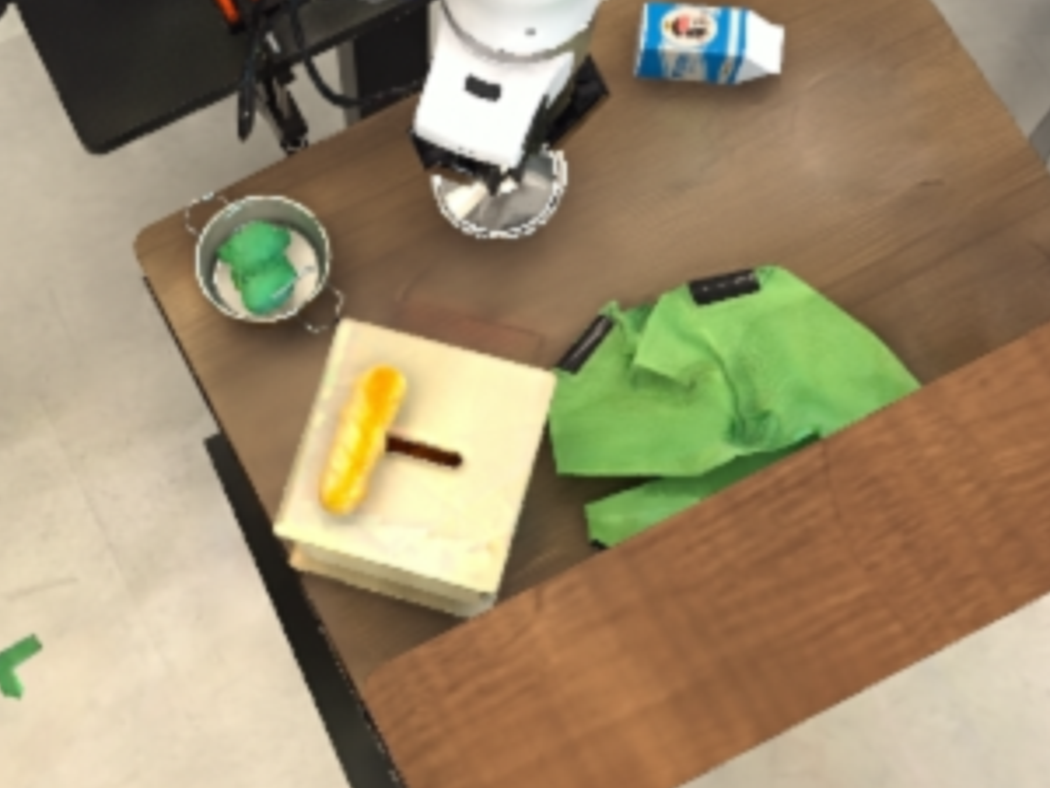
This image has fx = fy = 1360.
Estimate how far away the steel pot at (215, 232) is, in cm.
102.0
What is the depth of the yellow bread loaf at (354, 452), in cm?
87.2
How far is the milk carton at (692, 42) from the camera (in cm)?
104.6
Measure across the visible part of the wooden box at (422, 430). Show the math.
Actual size ≈ 18.5 cm
Edges: (376, 591), (447, 343)
Size in pixels = √((447 − 376)² + (591 − 343)²) = 258 px
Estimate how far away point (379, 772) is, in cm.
88.7
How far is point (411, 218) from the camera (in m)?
1.028
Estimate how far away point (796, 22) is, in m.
1.042
